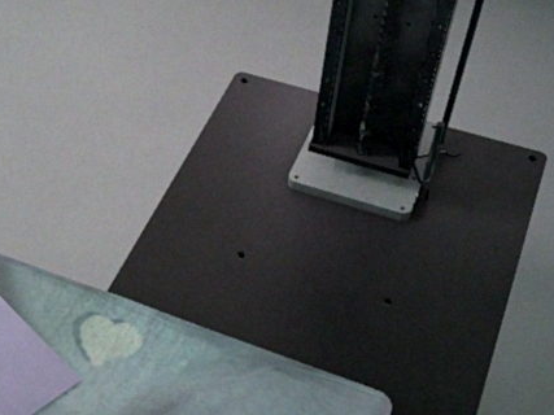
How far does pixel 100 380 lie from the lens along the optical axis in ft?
3.502

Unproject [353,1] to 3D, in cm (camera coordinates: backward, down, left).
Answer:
(-128.3, -24.9, -8.9)

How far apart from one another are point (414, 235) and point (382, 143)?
134 millimetres

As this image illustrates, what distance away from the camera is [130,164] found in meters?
1.978

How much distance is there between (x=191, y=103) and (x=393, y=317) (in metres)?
0.943

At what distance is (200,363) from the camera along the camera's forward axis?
1.094 meters

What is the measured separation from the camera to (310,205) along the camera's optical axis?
4.637ft

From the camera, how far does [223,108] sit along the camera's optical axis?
1.534 meters

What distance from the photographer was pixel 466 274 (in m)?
1.353

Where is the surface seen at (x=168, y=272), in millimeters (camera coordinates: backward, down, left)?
(-1312, 84, 141)

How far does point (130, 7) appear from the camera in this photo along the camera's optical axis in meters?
2.315

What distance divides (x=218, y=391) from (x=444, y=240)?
0.447 m

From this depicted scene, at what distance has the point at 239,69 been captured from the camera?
219.3cm

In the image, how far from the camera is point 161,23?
228.1 cm

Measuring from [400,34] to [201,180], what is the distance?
33.4 centimetres

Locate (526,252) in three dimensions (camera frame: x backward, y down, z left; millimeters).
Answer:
(-1904, 82, -438)

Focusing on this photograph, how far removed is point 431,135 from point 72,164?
0.768 meters
